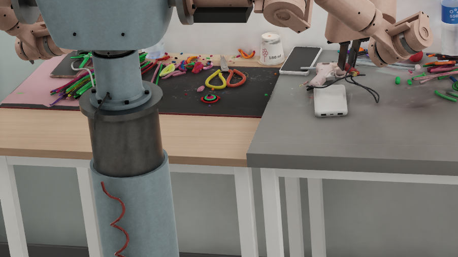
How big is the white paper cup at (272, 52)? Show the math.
True span ≈ 9.1 cm
Edges: (272, 32), (272, 65)
Span in the image = 65 - 32 = 33 px
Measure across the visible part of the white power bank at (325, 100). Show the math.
True span ≈ 7.9 cm
Edges: (314, 101), (346, 99)
Span in the image = sqrt((346 - 314)^2 + (101 - 99)^2) = 32 px
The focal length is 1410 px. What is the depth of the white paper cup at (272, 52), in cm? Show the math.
Distance = focal length * true span / span in the image = 1410 * 9.1 / 33 = 388.8 cm
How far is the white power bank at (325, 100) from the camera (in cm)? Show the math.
Distance = focal length * true span / span in the image = 1410 * 7.9 / 32 = 348.1 cm
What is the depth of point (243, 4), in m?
2.91
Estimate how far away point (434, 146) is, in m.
3.27
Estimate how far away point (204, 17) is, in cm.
293.4
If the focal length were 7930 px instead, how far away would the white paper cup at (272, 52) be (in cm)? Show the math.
Distance = focal length * true span / span in the image = 7930 * 9.1 / 33 = 2186.8 cm
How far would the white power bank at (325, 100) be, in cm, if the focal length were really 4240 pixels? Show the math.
Distance = focal length * true span / span in the image = 4240 * 7.9 / 32 = 1046.8 cm
